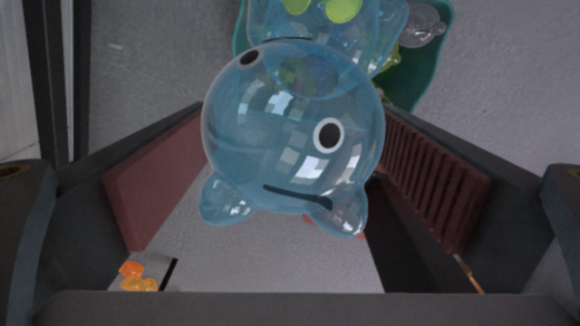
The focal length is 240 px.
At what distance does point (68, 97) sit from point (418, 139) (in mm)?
973

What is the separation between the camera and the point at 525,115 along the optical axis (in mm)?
827

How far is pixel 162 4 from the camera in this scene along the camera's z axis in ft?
2.17

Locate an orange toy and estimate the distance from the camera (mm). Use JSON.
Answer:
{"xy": [131, 268], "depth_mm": 1156}

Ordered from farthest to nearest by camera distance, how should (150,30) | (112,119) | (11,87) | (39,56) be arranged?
1. (112,119)
2. (150,30)
3. (11,87)
4. (39,56)

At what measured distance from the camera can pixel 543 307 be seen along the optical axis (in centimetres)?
2.4

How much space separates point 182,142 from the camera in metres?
0.08

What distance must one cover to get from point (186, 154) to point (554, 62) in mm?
1105

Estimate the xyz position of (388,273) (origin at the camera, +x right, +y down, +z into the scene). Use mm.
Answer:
(269, 302, 671)

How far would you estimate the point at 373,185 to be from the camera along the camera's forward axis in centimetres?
88.0

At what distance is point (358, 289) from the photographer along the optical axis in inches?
52.47

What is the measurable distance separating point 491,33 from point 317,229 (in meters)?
0.90

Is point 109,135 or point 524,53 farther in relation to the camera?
point 109,135

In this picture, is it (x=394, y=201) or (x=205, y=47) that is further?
(x=394, y=201)

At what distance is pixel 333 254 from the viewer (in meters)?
1.18

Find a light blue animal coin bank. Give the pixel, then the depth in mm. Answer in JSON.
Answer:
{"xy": [285, 95], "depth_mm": 74}

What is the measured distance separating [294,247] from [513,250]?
3.866ft

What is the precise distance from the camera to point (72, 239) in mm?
43

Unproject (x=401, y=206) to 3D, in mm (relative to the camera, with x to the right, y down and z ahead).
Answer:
(353, 140, 779)
